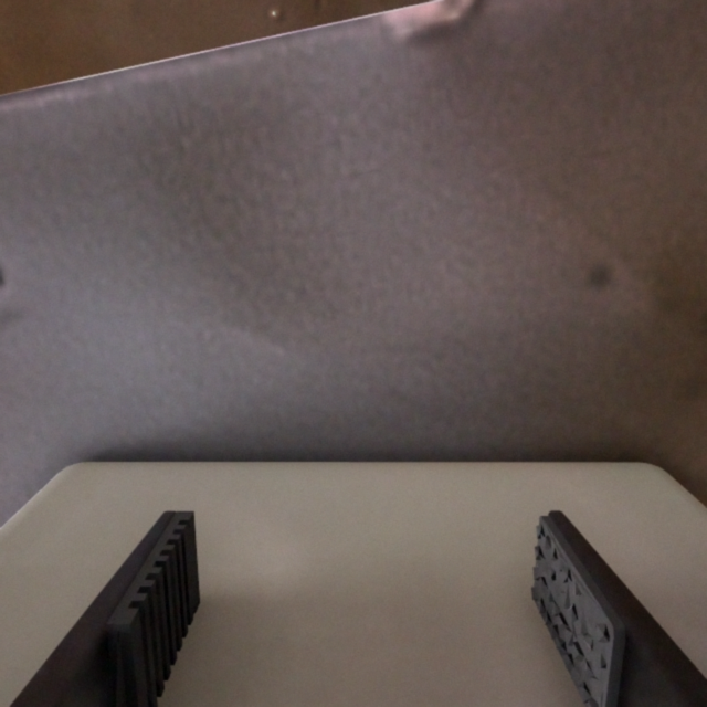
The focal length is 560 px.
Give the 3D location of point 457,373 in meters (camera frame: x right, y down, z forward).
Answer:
(0.037, 0.007, 0.201)

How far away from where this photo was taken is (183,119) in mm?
178

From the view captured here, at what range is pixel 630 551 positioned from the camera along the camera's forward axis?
15.4 centimetres

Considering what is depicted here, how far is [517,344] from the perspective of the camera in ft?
0.649

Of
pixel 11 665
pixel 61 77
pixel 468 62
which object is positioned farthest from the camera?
pixel 61 77

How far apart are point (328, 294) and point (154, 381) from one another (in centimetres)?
7.1

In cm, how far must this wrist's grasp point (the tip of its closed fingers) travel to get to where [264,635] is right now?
2.8

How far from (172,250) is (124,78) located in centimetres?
5.4

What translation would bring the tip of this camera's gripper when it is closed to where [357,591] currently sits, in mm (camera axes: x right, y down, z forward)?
(-1, 11, 6)

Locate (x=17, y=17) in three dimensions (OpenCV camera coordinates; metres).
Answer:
(-0.523, -0.523, 0.871)

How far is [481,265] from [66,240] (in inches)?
5.50

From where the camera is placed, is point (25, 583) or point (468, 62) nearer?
point (25, 583)

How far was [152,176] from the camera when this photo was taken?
0.598ft

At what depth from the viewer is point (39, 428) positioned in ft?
0.678

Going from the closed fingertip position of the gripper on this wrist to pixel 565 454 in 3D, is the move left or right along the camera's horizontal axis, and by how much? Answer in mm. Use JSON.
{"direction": "right", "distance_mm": 77}

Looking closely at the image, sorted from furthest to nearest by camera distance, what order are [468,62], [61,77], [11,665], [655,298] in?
[61,77] > [655,298] > [468,62] > [11,665]

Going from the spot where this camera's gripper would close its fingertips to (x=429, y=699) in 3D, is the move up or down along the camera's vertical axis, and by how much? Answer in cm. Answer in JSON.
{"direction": "down", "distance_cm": 1.9}

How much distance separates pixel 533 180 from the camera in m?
0.183

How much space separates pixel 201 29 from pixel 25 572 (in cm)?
93.5

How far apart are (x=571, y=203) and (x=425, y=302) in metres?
0.057

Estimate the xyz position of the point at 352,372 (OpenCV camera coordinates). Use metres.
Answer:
(0.000, 0.007, 0.201)

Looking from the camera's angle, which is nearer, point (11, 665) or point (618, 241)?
point (11, 665)

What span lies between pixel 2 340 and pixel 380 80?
156mm

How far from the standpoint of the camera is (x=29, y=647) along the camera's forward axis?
0.399 feet

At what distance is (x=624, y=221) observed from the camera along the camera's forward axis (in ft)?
0.611

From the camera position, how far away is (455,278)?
0.191m

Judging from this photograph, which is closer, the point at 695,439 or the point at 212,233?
the point at 212,233
